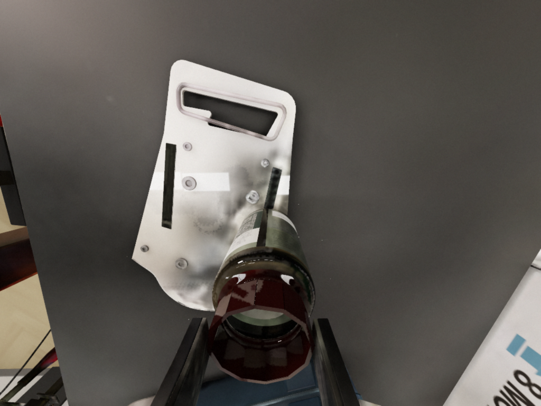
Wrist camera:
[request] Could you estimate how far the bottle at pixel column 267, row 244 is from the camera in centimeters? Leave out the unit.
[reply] 9.6
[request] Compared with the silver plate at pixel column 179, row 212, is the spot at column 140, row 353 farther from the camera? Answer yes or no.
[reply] Yes
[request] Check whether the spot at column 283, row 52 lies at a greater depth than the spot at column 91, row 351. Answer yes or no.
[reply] No
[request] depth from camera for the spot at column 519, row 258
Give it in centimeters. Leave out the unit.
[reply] 22.2
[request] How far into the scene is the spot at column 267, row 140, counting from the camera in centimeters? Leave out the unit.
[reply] 16.0
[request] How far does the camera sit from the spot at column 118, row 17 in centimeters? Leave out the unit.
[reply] 15.4
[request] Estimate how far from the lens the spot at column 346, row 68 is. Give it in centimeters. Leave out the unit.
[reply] 16.6
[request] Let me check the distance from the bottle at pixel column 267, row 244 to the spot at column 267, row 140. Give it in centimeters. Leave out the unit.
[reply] 10.9
